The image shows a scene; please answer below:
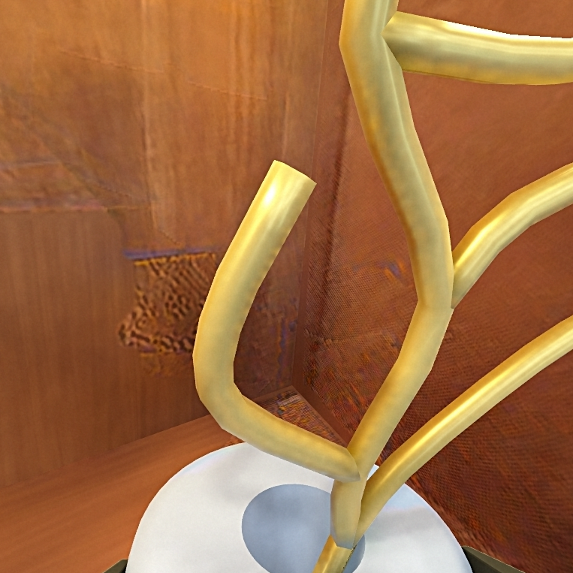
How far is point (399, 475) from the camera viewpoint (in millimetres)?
88

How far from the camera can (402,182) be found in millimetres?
61

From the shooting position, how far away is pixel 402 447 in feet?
0.29

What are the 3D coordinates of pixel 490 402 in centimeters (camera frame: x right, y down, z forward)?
(4.2, 2.4, 8.9)

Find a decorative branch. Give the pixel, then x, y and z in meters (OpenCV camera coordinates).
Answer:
(374, 41), at (0.010, -0.028, 0.052)

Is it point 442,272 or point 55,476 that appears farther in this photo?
point 55,476

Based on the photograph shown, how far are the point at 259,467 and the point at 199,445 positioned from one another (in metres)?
0.18

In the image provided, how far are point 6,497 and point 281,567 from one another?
7.42 inches

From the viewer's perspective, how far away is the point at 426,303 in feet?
0.24

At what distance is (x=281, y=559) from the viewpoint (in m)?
0.11

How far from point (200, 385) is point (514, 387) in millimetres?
66

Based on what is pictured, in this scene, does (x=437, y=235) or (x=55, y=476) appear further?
(x=55, y=476)

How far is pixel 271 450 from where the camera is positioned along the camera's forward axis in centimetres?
7.1

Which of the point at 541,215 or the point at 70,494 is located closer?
the point at 541,215

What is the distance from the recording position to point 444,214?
0.07 metres

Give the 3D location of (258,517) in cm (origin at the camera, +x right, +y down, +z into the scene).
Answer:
(-0.7, 5.9, 10.4)

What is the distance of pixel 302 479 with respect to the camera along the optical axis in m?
0.11
